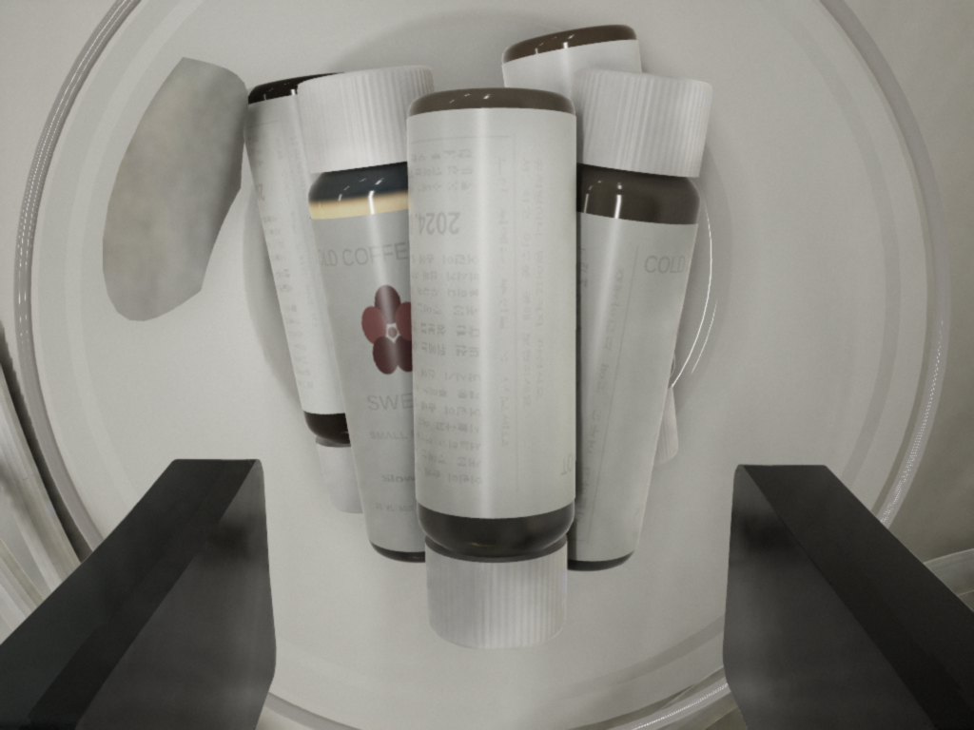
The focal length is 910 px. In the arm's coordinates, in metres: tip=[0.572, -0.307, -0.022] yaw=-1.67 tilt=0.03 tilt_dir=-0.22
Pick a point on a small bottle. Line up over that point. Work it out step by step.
Small bottle: at (494, 151)
Where the gripper would land: (495, 423)
Offset right in the image: about -0.001 m
Offset up in the image: about 0.036 m
Image right, in the arm's axes = (cos(yaw), sin(yaw)) = (cos(-1.67), sin(-1.67)) = (-0.099, -0.995)
Image up, in the arm's axes = (-sin(yaw), cos(yaw)) = (0.995, -0.099)
Move = offset right * image right + offset up * image up = -0.001 * (-0.099, -0.995) + 0.036 * (0.995, -0.099) = (0.036, -0.003) m
New position = tip + move = (0.572, -0.307) + (0.036, -0.003) = (0.608, -0.310) m
Distance to move = sqrt(0.036^2 + (-0.003)^2) = 0.036 m
Lined up already (within 0.02 m)? 0.036 >= 0.02, so no
